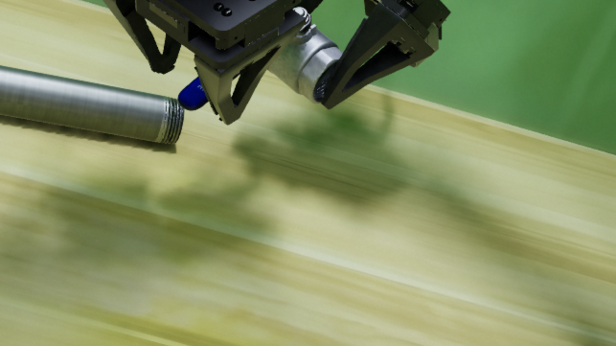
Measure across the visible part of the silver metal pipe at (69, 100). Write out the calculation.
True size ≈ 3.2 cm
Edge pixels: (65, 126), (73, 78)
Size in the image = √((73 - 65)² + (126 - 78)²) = 49 px
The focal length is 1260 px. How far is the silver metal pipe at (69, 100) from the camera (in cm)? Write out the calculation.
Distance = focal length × true size / size in the image = 1260 × 3.2 / 49 = 82.3 cm
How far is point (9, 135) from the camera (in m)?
0.81
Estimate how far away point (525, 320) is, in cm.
79.1
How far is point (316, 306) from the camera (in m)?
0.73
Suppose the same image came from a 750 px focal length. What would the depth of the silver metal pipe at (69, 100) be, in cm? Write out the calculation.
Distance = focal length × true size / size in the image = 750 × 3.2 / 49 = 49.0 cm
